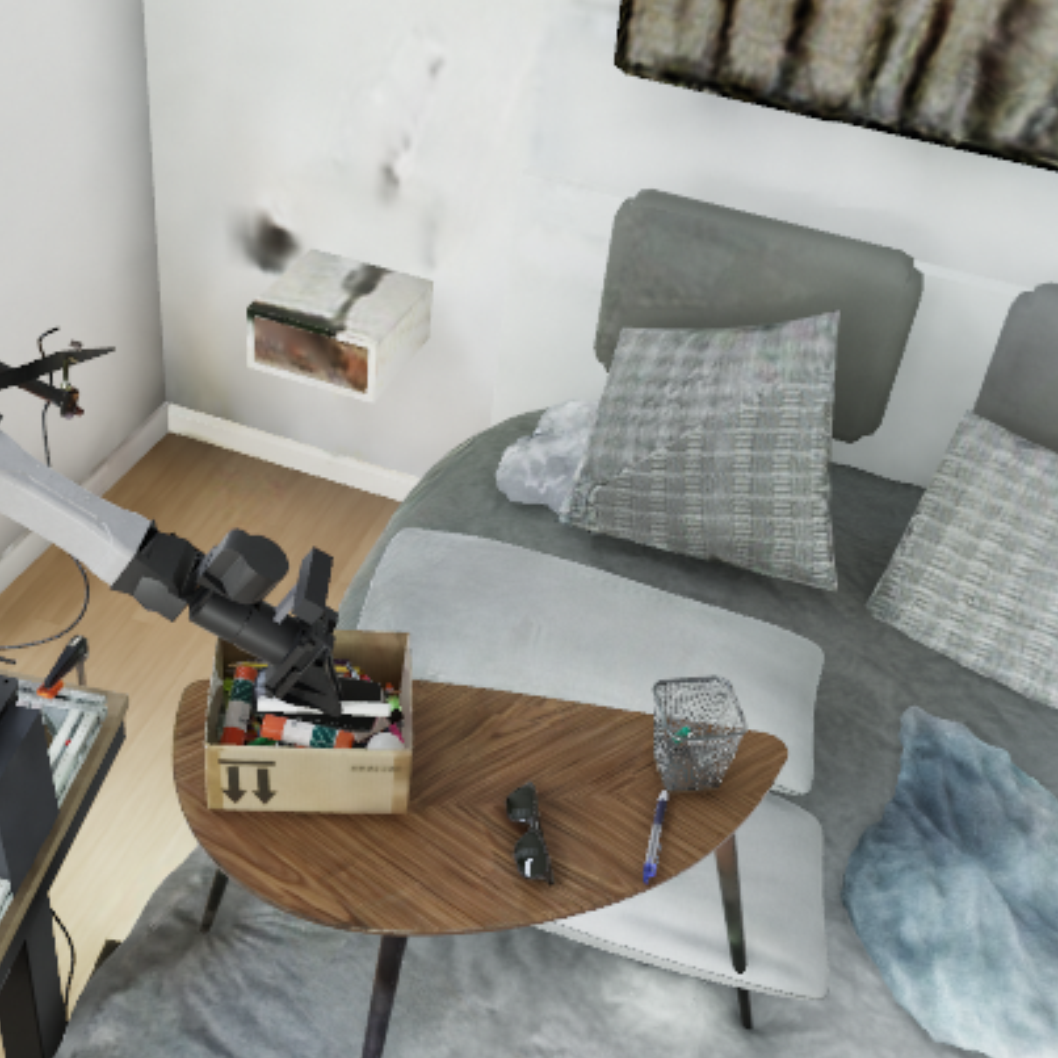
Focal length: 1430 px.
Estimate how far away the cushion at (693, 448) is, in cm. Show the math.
Real span ≈ 46.2 cm
Edges: (585, 447), (831, 450)
Span in pixels = sqrt((831 - 585)^2 + (450 - 447)^2) = 246 px
Distance = focal length * real span / span in pixels = 1430 * 46.2 / 246 = 268.6 cm
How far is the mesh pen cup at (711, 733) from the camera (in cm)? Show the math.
Real span ≈ 11.3 cm
Edges: (654, 735), (747, 732)
Span in pixels = sqrt((747 - 654)^2 + (735 - 732)^2) = 93 px
Distance = focal length * real span / span in pixels = 1430 * 11.3 / 93 = 173.8 cm
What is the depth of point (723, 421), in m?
2.619
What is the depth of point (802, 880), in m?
2.110
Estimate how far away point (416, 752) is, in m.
1.739
